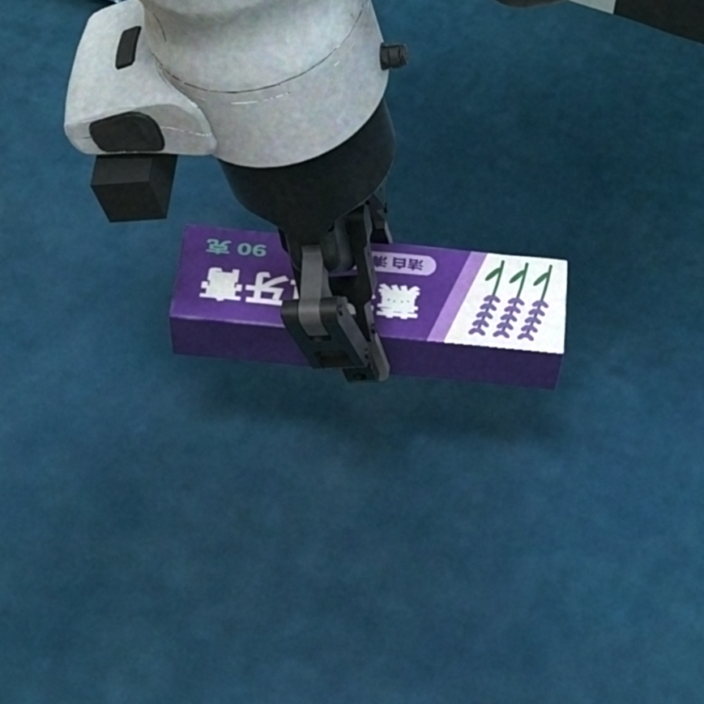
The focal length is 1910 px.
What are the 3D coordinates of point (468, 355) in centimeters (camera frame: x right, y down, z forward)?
(5.4, 0.2, 89.0)

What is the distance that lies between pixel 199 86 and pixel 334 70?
2.04 inches

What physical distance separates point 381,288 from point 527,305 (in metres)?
0.069

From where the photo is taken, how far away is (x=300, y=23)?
0.710 metres

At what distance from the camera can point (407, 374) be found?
2.981ft

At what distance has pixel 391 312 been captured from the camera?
0.891 m

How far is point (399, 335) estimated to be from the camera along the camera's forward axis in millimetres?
884

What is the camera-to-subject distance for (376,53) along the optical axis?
0.755 meters

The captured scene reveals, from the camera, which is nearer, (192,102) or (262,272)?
(192,102)

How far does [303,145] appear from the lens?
75.1 centimetres

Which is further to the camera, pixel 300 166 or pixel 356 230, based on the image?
pixel 356 230

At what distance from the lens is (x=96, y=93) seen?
2.523 ft

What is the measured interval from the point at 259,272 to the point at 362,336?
8.0cm

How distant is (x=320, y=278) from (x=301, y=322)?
21 mm

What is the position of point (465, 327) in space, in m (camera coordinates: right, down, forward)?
(0.053, -0.011, 0.887)

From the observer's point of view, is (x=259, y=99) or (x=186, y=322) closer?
(x=259, y=99)

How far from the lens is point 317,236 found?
31.72 inches
